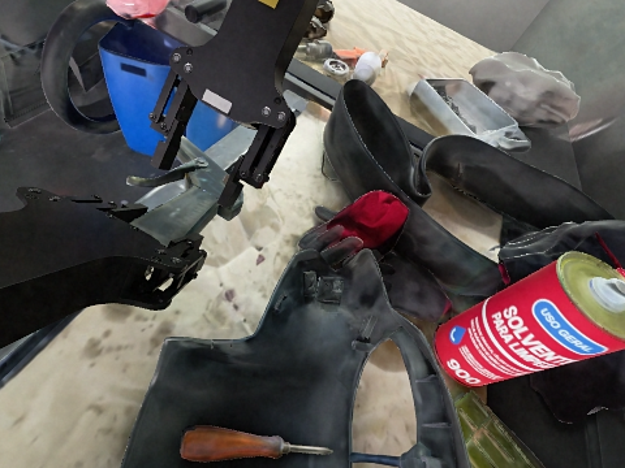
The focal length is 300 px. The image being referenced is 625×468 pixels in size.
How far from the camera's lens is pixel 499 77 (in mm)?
814

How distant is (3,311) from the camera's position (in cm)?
8.5

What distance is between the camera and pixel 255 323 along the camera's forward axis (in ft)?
1.176

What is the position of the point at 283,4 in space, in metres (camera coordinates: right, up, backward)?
(-0.018, 0.139, -0.183)

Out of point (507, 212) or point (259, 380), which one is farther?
point (507, 212)

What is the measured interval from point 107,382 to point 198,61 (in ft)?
0.964

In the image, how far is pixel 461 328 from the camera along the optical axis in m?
0.372

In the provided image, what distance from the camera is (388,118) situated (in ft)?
1.713

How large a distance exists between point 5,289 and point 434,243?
1.425 ft

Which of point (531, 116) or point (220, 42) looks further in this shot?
point (531, 116)

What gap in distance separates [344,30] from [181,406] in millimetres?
1036

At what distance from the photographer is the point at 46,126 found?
1345mm

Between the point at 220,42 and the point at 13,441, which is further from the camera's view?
the point at 13,441

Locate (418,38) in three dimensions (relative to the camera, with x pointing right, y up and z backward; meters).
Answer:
(0.370, 0.691, -1.095)

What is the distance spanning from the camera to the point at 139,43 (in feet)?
4.209

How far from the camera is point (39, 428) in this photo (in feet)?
0.811

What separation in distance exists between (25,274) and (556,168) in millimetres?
1040
